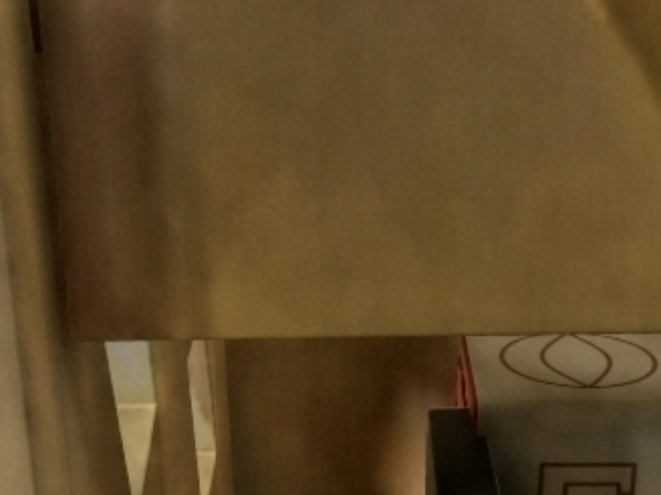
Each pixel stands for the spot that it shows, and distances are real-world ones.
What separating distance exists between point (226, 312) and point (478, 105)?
0.100 ft

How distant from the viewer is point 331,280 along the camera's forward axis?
0.119m

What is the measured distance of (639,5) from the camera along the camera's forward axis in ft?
0.366

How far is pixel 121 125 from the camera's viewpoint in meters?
0.116

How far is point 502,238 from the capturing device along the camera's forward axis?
11.7cm

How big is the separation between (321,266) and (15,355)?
2.8 cm

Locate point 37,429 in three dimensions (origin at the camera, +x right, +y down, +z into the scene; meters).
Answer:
(-0.026, 0.016, 0.113)

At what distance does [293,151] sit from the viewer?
0.116m

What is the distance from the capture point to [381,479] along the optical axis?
0.258 meters

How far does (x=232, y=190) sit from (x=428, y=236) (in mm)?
18

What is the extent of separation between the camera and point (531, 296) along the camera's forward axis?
118 millimetres

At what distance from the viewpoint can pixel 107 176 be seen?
117mm

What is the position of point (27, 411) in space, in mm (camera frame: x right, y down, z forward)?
(-26, 14, 111)

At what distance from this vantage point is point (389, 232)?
117 millimetres

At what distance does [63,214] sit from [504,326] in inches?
1.66

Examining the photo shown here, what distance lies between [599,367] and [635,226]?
55 mm

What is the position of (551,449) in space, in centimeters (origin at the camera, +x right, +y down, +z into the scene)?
(2.8, 2.6, 15.8)
